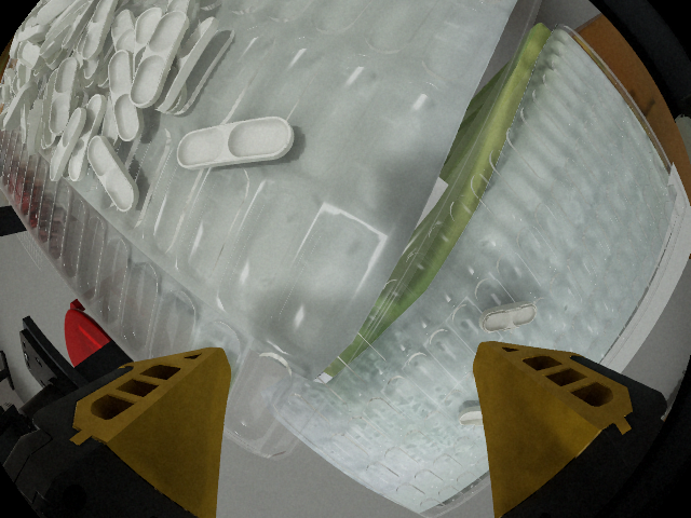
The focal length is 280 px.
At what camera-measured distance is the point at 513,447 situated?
5.5cm

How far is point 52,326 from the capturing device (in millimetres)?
861

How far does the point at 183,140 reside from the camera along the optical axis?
115 millimetres

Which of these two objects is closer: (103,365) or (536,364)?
(536,364)

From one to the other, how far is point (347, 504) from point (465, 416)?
1.34 meters

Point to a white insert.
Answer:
[272, 142]

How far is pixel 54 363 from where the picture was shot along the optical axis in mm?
154

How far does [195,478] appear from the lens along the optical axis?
5.3 cm

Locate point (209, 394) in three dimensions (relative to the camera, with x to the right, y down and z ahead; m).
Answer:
(-0.044, 0.044, 0.075)

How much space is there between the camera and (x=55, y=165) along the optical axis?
0.12 m

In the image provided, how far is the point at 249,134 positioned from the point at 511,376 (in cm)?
14.0

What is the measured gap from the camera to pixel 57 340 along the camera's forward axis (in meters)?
0.88

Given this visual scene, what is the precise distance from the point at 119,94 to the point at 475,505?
211.0cm

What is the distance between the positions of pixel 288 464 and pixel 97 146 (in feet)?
4.22

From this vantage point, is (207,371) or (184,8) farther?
(184,8)

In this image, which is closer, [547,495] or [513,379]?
[547,495]

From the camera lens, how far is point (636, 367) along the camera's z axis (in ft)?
2.82

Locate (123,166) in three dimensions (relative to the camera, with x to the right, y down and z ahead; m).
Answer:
(-0.136, -0.056, 0.124)
